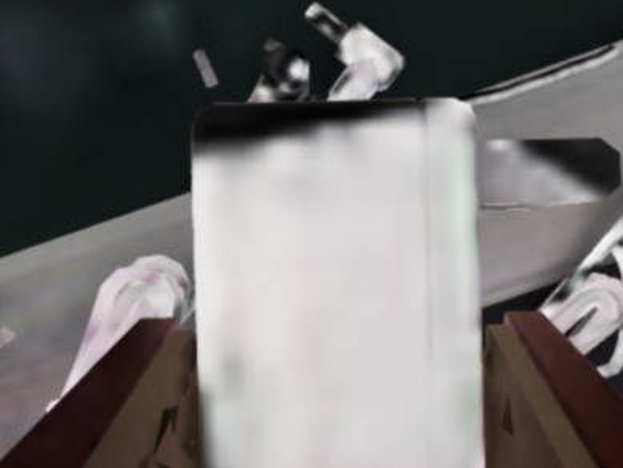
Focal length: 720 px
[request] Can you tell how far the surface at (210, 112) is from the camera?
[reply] 6.3 cm
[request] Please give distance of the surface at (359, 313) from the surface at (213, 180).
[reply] 1.7 cm
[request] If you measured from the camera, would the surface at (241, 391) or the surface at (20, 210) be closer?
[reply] the surface at (241, 391)
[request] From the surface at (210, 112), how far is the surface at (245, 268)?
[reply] 1.4 cm
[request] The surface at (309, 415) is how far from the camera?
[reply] 6.2 cm
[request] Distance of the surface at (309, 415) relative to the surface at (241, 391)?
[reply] 0.6 cm
